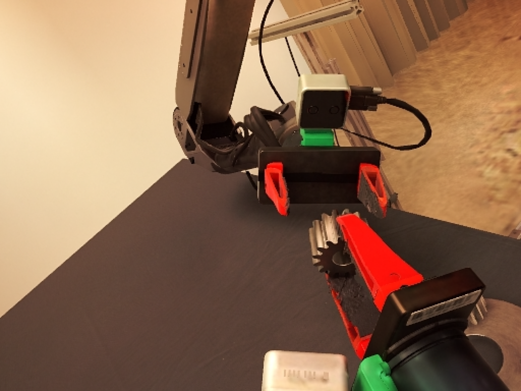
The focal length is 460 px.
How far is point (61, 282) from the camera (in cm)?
112.8
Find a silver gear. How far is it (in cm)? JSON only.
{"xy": [328, 247], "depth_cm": 29.7}
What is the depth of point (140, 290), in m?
0.879
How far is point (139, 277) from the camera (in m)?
0.923
